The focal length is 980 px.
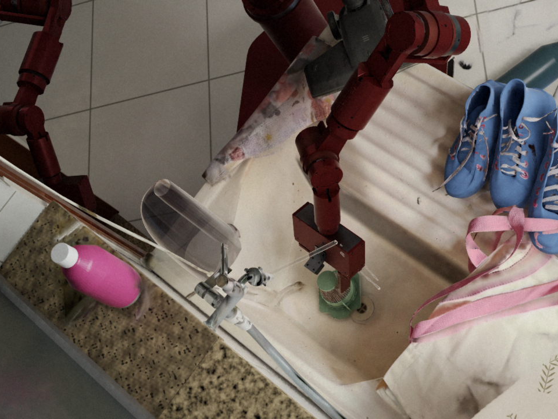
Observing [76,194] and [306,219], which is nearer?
[306,219]

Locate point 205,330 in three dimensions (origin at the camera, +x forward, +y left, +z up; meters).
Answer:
(1.364, 0.102, -0.168)

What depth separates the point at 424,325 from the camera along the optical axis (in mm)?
1580

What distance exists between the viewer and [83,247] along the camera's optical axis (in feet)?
4.333

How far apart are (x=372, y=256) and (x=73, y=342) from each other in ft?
2.372

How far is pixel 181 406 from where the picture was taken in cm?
133.7

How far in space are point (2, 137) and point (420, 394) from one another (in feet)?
4.549

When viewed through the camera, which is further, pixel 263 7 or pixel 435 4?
pixel 263 7

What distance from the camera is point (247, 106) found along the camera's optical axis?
8.686ft

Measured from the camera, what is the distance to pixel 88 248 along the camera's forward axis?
1321 mm

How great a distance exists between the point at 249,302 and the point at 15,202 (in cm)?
55.1

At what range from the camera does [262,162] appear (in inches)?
74.18

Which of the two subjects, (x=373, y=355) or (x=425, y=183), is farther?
(x=373, y=355)

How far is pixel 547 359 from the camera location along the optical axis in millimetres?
1508

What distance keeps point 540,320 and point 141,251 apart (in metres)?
0.773

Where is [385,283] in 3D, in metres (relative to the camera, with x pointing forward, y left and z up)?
(1.935, -0.209, -0.145)

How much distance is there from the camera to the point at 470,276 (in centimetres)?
158.5

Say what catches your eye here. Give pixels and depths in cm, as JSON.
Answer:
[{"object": "cream tote bag", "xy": [524, 309], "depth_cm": 154.5}]
